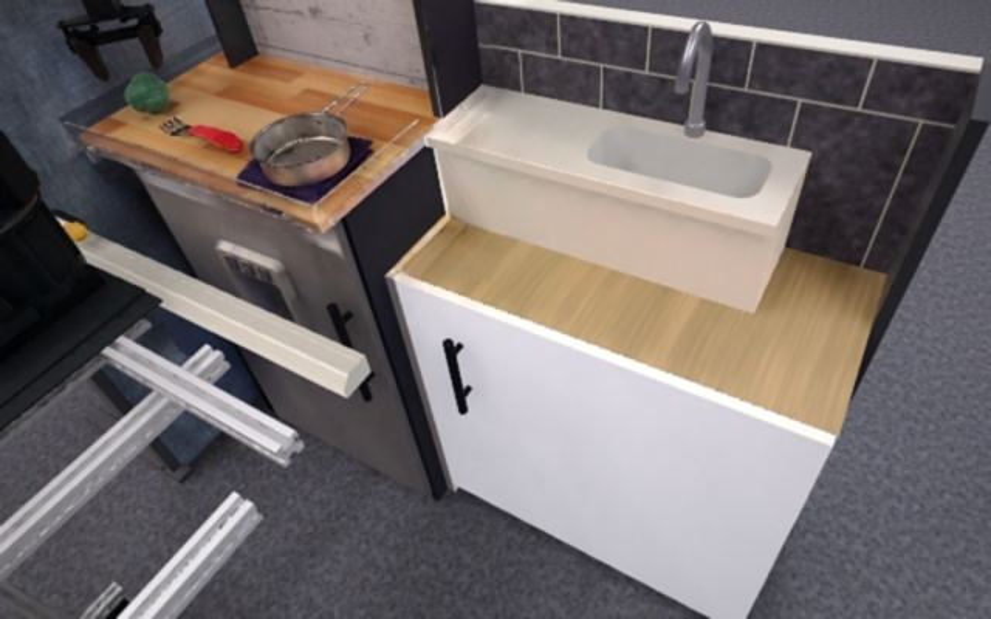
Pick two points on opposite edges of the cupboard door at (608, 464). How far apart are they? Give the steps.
Actual size ~ 45.5 cm
Endpoints: (427, 397), (789, 532)
Size in the image = sqrt((789 - 427)**2 + (532 - 397)**2) = 386 px
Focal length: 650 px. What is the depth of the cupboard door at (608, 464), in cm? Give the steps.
Distance = focal length * actual size / size in the image = 650 * 45.5 / 386 = 76.6 cm
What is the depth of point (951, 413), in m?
1.081
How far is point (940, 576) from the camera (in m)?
0.908
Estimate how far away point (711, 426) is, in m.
0.598
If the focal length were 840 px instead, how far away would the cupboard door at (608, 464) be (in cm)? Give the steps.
Distance = focal length * actual size / size in the image = 840 * 45.5 / 386 = 99.0 cm
